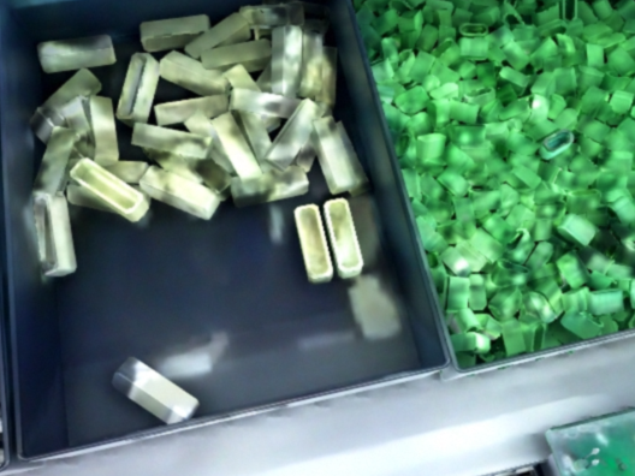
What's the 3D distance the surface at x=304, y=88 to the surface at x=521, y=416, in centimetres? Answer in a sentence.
Measured in 3D, the distance from the surface at x=304, y=88 to the surface at x=521, y=416 is 18.0 cm.
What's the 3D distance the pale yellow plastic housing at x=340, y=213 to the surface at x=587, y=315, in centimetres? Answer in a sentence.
Measured in 3D, the distance from the pale yellow plastic housing at x=340, y=213 to the surface at x=587, y=315 is 11.8 cm.
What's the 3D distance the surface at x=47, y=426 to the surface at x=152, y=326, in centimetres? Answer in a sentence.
Measured in 3D, the distance from the surface at x=47, y=426 to the surface at x=152, y=326 is 5.8 cm.
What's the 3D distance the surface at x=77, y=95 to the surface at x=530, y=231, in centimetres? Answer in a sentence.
Measured in 3D, the distance from the surface at x=77, y=95 to the surface at x=530, y=231 is 22.5 cm.
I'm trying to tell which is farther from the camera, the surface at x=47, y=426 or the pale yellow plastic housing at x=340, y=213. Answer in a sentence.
Measured from the camera, the farther of the surface at x=47, y=426 and the pale yellow plastic housing at x=340, y=213 is the pale yellow plastic housing at x=340, y=213.
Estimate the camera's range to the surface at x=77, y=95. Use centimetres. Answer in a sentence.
From where the picture was taken, the surface at x=77, y=95 is about 31.8 cm away.
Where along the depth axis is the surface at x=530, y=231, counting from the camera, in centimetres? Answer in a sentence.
The picture puts the surface at x=530, y=231 at a depth of 28.9 cm.
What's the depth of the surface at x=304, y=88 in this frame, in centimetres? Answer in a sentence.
The range from the camera to the surface at x=304, y=88 is 31.3 cm.
